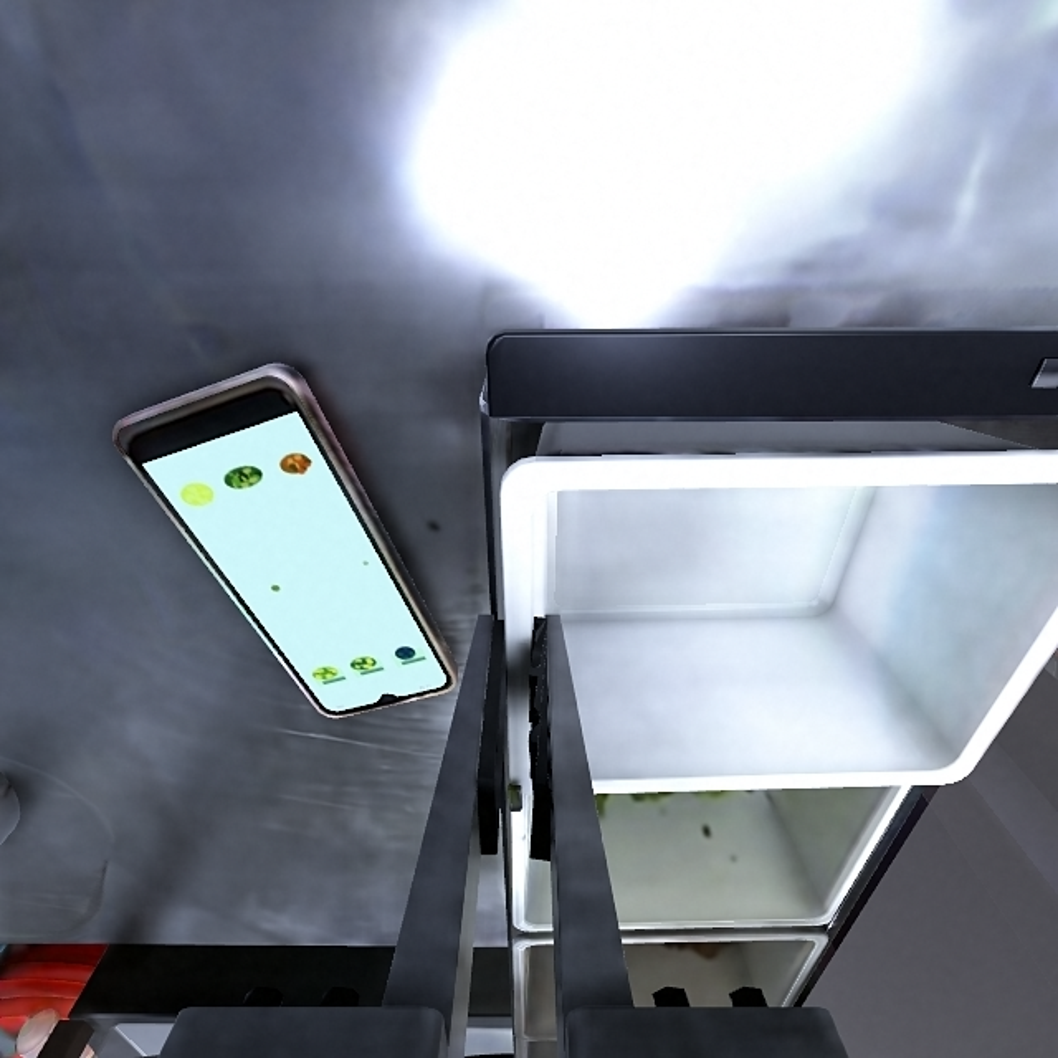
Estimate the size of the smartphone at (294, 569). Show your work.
Physical span ≈ 16.3 cm
Edge pixels: (198, 390), (370, 710)
Apparent span = √((370 − 198)² + (710 − 390)²) = 363 px
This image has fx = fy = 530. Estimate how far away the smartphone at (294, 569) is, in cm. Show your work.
Depth = focal length × physical span / apparent span = 530 × 16.3 / 363 = 23.8 cm
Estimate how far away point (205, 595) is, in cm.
24.4
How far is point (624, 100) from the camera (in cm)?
15.3
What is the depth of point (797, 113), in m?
0.15
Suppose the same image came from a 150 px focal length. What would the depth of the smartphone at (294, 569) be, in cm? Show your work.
Depth = focal length × physical span / apparent span = 150 × 16.3 / 363 = 6.7 cm
